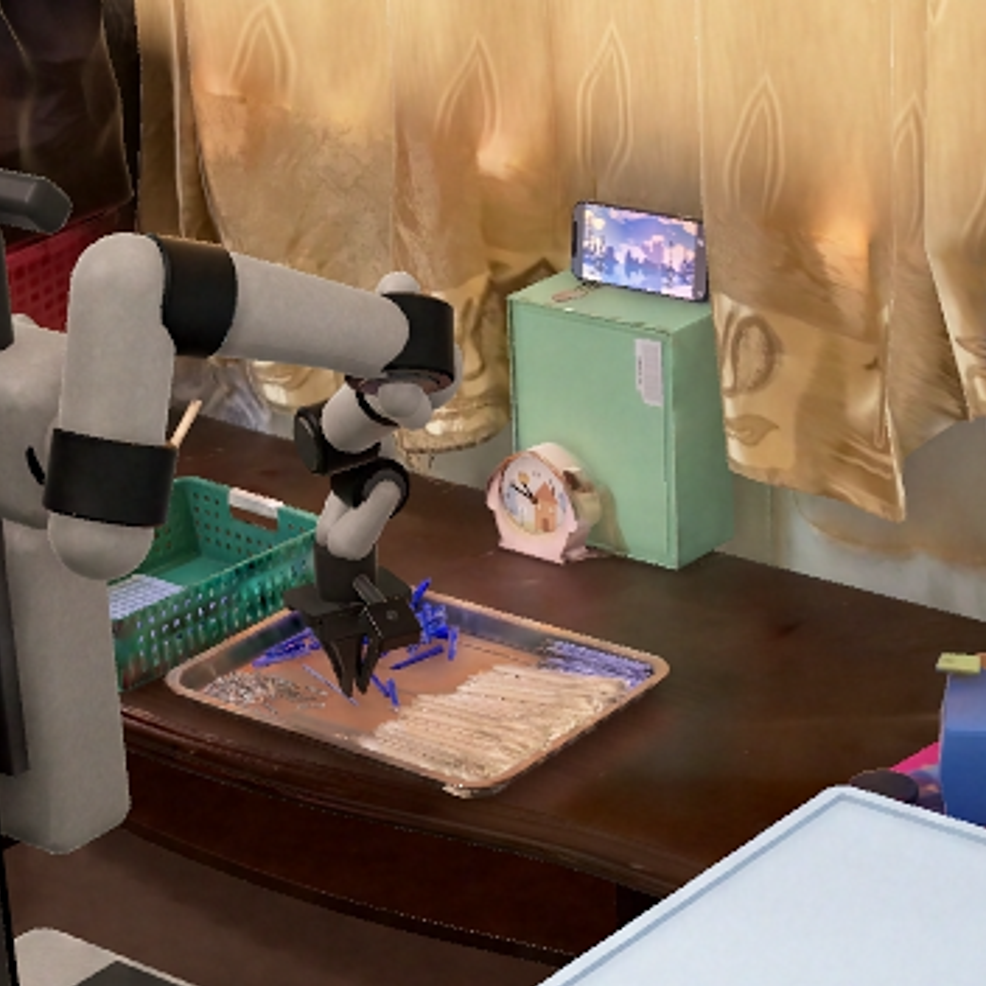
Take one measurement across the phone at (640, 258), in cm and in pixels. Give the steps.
True size ≈ 8.2 cm
Edge pixels: (634, 291), (650, 210)
Size in pixels = √((650 - 634)² + (291 - 210)²) = 83 px
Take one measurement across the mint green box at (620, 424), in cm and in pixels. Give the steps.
True size ≈ 26.6 cm
Edge pixels: (614, 285), (627, 557)
Size in pixels = √((627 - 614)² + (557 - 285)²) = 272 px
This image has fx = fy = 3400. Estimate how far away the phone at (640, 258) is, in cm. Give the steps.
Distance = focal length · true size / size in pixels = 3400 · 8.2 / 83 = 335.9 cm
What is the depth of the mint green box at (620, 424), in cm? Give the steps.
Distance = focal length · true size / size in pixels = 3400 · 26.6 / 272 = 332.5 cm
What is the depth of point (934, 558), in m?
3.23
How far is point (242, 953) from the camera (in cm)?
332.4
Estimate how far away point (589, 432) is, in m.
3.33
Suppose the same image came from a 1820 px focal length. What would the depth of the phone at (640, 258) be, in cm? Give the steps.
Distance = focal length · true size / size in pixels = 1820 · 8.2 / 83 = 179.8 cm
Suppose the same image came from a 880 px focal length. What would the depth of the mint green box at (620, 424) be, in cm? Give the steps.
Distance = focal length · true size / size in pixels = 880 · 26.6 / 272 = 86.1 cm
